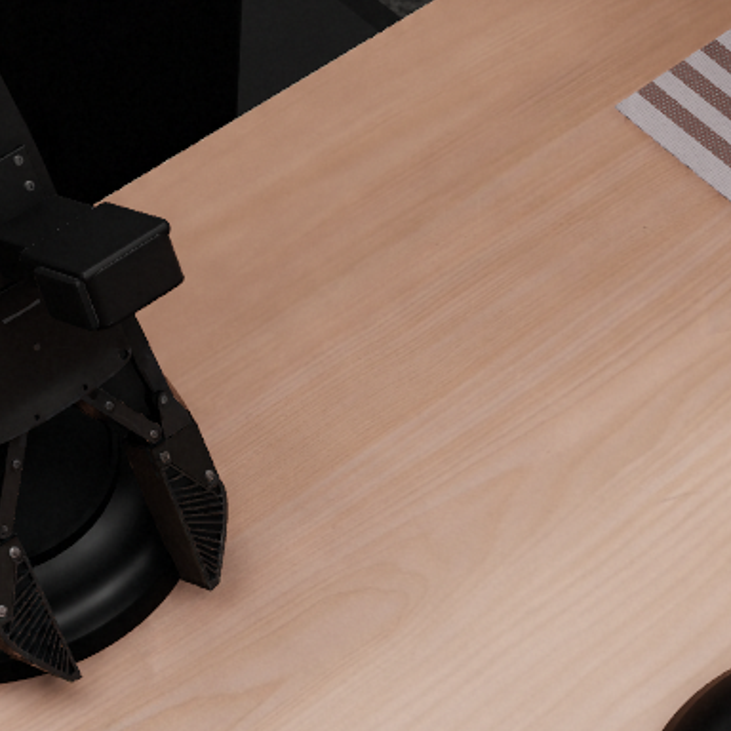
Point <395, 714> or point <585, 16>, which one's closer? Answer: point <395, 714>
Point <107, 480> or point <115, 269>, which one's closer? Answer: point <115, 269>
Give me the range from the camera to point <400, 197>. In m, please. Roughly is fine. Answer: 1.5
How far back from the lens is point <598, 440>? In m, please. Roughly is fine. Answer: 1.4
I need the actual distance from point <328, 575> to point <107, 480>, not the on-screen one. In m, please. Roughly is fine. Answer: 0.1
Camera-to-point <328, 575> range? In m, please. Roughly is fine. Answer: 1.4
